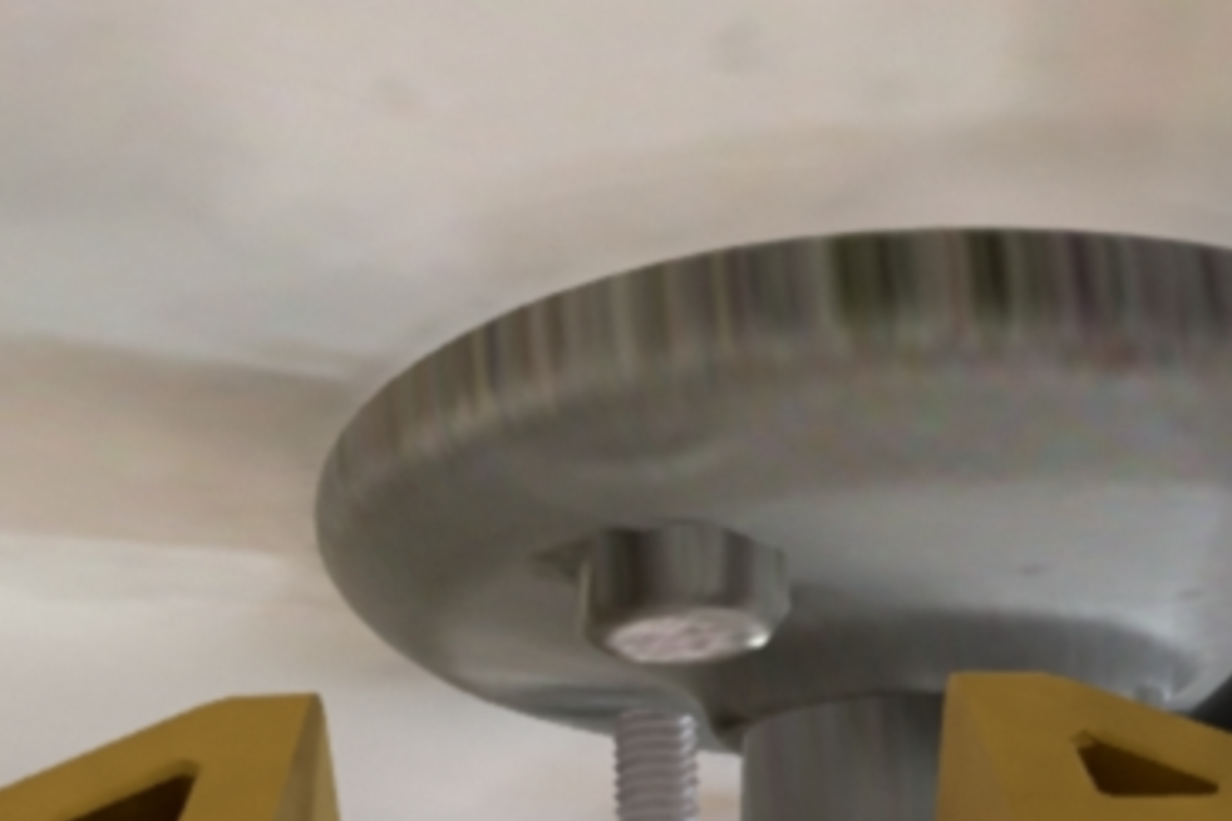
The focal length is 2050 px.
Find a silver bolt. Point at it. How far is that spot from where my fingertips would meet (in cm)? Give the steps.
Where the fingertips would meet: pixel (636, 744), depth ≈ 9.6 cm
Silver bolt: pixel (691, 614), depth ≈ 10.6 cm
Ahead = object depth - fingertip depth = 10.6 - 9.6 = 1.0 cm
Right of the fingertips ≈ 0.3 cm
Down from the fingertips ≈ -0.4 cm
Straight-line distance = sqrt(ahead^2 + right^2 + down^2) = sqrt(1.0^2 + 0.3^2 + (-0.4)^2) = 1.1 cm
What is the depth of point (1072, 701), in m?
0.087
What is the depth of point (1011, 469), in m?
0.098
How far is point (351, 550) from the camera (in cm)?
12.0
